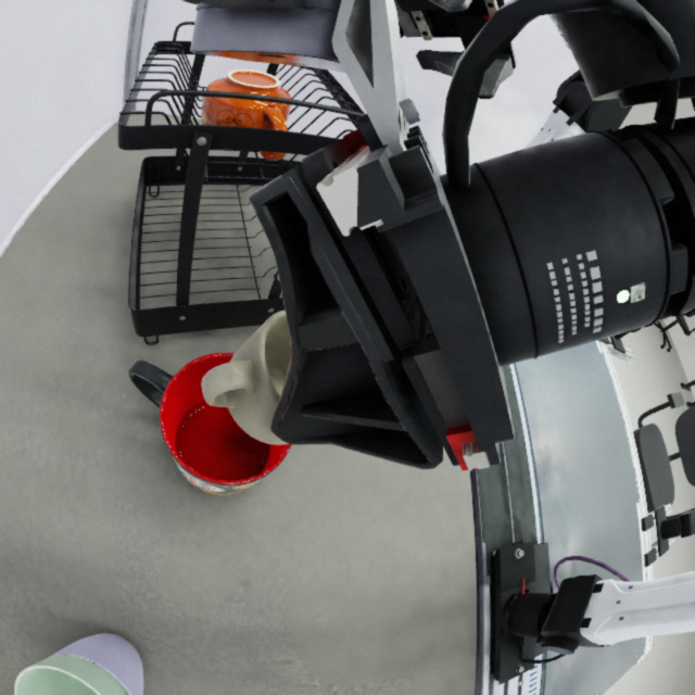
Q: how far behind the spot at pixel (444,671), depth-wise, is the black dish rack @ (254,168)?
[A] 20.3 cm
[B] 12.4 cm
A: [A] 20.3 cm
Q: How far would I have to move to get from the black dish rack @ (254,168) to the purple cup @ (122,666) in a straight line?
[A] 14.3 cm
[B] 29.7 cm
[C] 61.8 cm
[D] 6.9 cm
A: [C] 61.8 cm
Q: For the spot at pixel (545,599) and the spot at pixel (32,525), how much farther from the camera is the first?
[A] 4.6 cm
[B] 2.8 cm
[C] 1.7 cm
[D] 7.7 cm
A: [D] 7.7 cm
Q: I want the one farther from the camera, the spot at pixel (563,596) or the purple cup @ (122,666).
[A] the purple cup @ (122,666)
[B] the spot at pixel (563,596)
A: [B] the spot at pixel (563,596)
